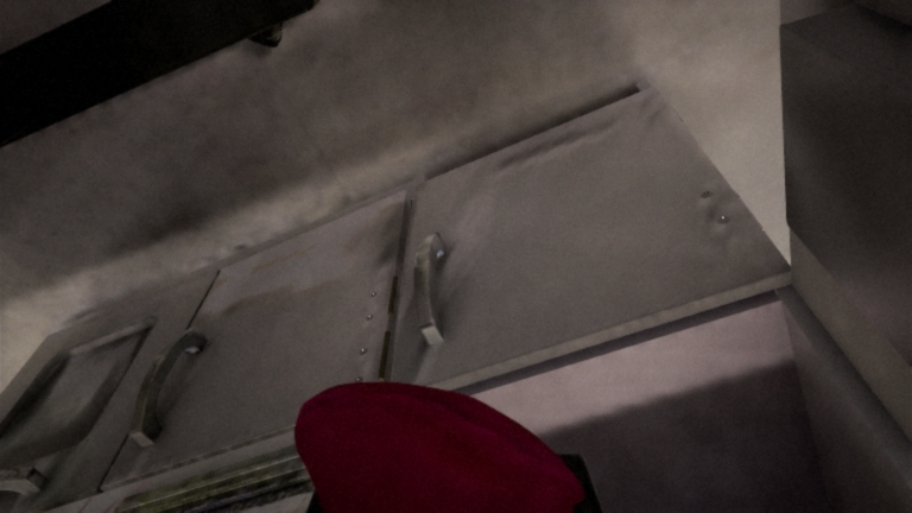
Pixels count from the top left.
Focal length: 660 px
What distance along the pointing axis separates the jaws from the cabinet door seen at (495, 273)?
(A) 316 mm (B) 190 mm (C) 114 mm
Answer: A
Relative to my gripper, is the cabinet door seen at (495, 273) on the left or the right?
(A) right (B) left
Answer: A
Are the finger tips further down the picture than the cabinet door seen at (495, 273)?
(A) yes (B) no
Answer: A
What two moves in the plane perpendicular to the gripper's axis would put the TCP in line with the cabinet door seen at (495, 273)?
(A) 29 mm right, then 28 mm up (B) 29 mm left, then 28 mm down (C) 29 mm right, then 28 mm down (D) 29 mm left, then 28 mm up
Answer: C
